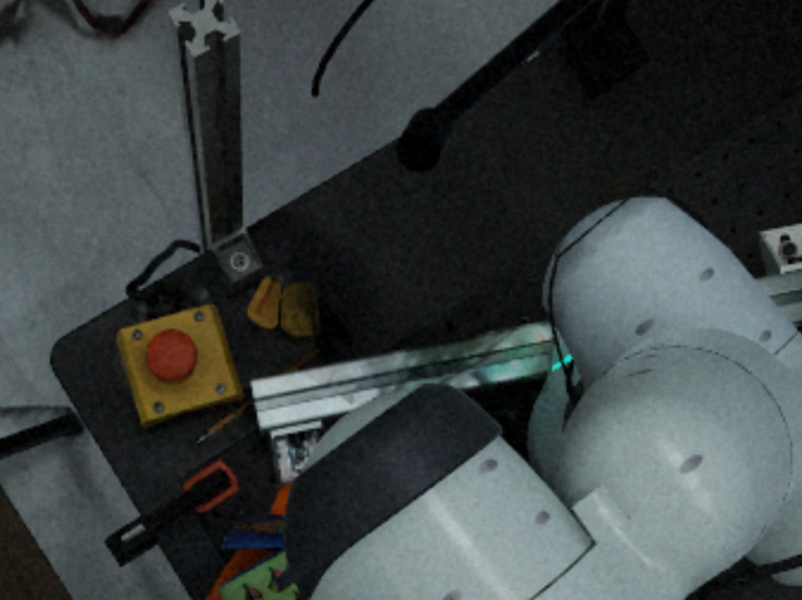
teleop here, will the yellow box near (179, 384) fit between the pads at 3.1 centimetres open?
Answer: no
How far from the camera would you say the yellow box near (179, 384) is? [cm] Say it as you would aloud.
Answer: one hundred forty-nine centimetres
